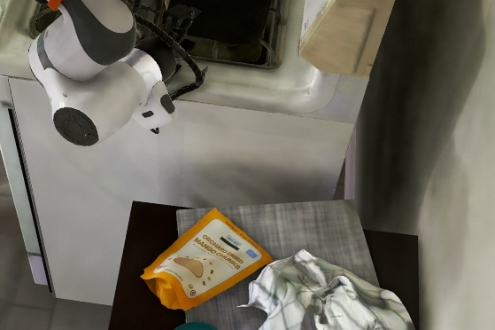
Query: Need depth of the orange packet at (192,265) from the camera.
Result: 1.42 m
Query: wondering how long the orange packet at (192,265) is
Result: 0.19 m
